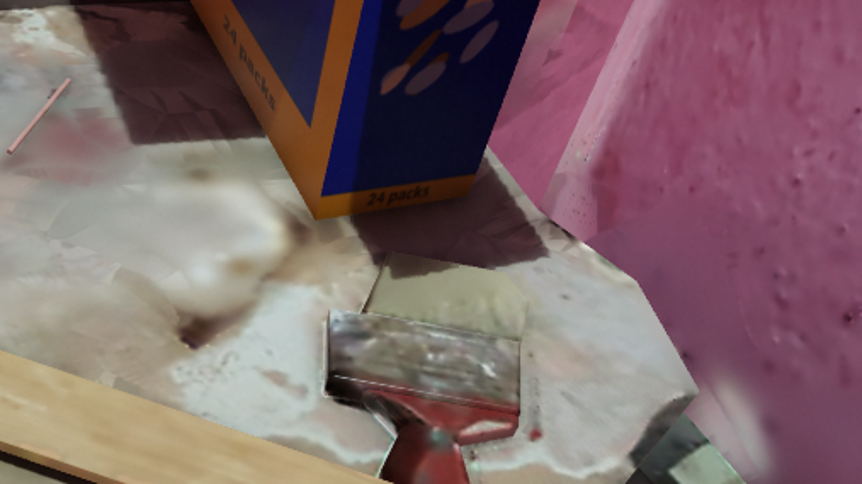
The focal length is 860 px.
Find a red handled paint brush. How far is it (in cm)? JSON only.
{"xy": [442, 389], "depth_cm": 37.4}
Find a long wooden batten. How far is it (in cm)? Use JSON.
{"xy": [150, 435], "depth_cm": 31.8}
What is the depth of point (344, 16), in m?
0.38
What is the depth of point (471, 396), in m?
0.38
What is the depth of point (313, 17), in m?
0.41
